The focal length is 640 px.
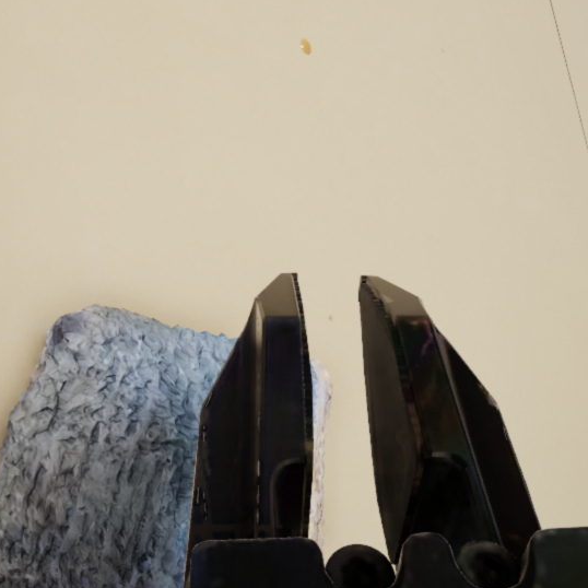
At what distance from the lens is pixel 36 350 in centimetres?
20.8

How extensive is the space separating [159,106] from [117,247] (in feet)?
0.20

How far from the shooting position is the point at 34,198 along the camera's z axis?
0.704ft

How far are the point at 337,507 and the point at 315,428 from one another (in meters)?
0.07

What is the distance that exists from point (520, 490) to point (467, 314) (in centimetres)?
31.7

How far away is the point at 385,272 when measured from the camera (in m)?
0.34

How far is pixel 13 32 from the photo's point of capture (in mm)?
219

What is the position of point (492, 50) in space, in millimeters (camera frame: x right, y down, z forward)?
(142, -174, 458)

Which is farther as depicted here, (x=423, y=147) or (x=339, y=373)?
(x=423, y=147)

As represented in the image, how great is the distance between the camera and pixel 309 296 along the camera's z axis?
296 mm

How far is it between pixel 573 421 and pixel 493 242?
0.508ft

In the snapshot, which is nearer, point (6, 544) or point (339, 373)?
point (6, 544)

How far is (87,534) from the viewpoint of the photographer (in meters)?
0.19

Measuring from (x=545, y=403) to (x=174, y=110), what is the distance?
12.78 inches

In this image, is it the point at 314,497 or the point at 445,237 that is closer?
the point at 314,497

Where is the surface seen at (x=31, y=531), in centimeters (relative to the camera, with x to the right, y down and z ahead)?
(-7.5, 6.8, 18.2)

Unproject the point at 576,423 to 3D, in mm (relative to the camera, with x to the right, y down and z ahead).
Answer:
(210, 96, 469)

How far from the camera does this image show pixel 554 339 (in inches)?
18.23

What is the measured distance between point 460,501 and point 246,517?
26 mm

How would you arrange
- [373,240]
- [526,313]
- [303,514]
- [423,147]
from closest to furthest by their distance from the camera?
[303,514], [373,240], [423,147], [526,313]

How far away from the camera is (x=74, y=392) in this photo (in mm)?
185

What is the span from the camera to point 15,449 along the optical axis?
18.3 centimetres

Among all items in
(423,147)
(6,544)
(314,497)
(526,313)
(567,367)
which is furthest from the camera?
(567,367)
